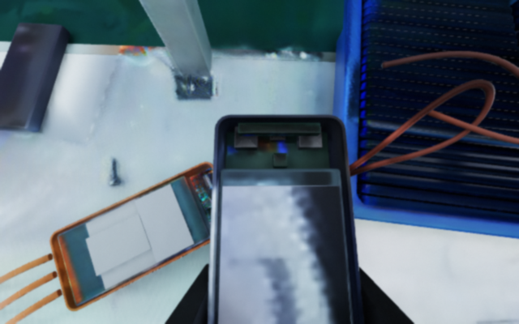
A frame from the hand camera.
Input: Determine the displacement, expressed in the gripper frame, that brings the fingertips to the black power bank near x=37, y=53. No need to be exact.
Output: 28 centimeters left, 10 centimeters up, 21 centimeters forward
Input: Sideways adjustment for the orange power bank case near x=67, y=237? No need to be exact.
Output: 17 centimeters left
Input: How far forward until the jaws are level with the orange power bank case near x=67, y=237? No need to be exact.
Output: Approx. 5 centimeters
